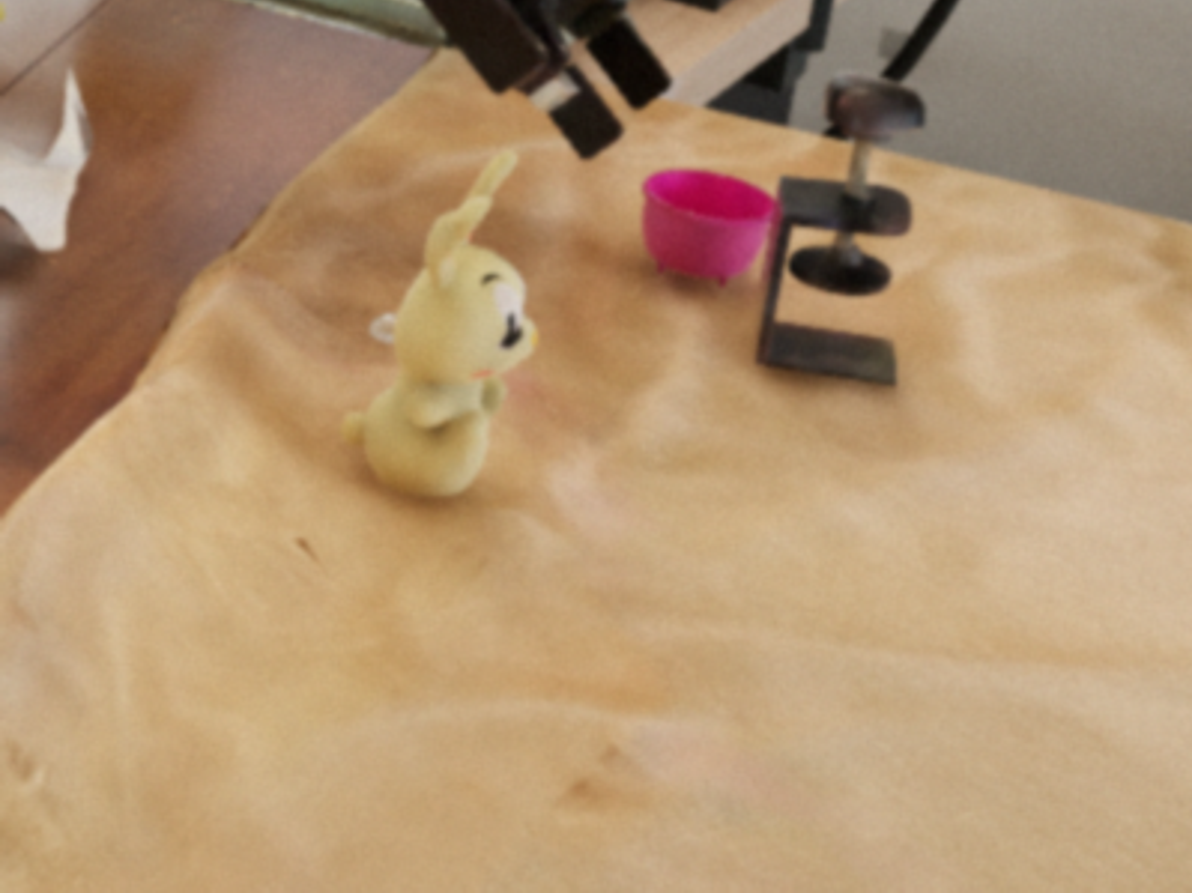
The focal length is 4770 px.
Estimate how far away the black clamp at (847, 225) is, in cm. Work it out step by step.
Physical span ≈ 5.7 cm
Edge pixels: (771, 217), (905, 232)
Span in the image = √((905 − 771)² + (232 − 217)²) = 135 px
Depth = focal length × physical span / span in the image = 4770 × 5.7 / 135 = 201.4 cm
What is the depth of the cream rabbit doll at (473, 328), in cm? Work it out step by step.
Physical span ≈ 5.1 cm
Edge pixels: (406, 297), (528, 354)
Span in the image = √((528 − 406)² + (354 − 297)²) = 135 px
Depth = focal length × physical span / span in the image = 4770 × 5.1 / 135 = 180.2 cm
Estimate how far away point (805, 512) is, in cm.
187.8
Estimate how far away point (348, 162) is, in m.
2.127
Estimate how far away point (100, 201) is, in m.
2.039
